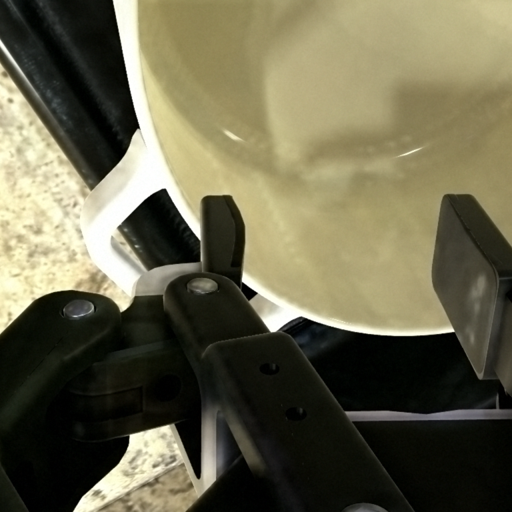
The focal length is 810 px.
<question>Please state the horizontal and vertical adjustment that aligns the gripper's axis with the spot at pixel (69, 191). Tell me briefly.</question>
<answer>Shift 3.8 inches to the left and 3.4 inches down.</answer>
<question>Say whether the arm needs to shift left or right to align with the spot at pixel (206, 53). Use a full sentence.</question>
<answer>Aligning the TCP with the spot at pixel (206, 53) requires a shift to the left.</answer>
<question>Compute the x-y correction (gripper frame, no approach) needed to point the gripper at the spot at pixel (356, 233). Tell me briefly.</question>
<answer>You'd move 1.4 inches to the right and 2.7 inches down.</answer>
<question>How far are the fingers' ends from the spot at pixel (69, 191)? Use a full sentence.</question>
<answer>The separation between the fingertips and the spot at pixel (69, 191) measures 10.6 inches.</answer>
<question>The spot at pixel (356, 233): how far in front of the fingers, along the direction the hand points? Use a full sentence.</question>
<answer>Depth-wise, along the approach, the spot at pixel (356, 233) lies in front of the fingers by 5.7 inches.</answer>
